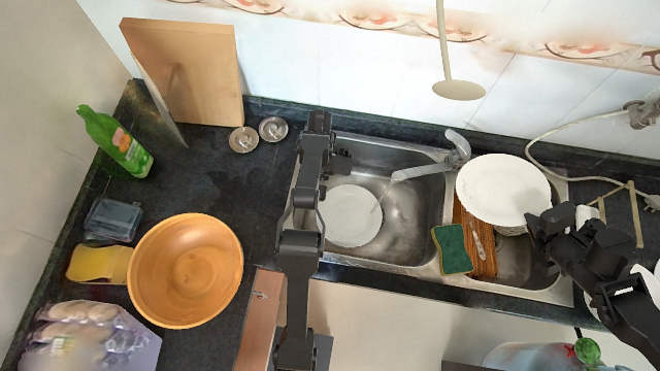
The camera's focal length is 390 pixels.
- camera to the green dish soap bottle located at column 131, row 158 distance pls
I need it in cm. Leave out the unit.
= 98.3
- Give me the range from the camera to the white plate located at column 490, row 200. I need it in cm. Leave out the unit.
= 88.2
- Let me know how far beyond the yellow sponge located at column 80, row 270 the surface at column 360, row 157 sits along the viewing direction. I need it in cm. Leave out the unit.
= 24.8
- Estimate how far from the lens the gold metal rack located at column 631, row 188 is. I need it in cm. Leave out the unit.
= 87.6
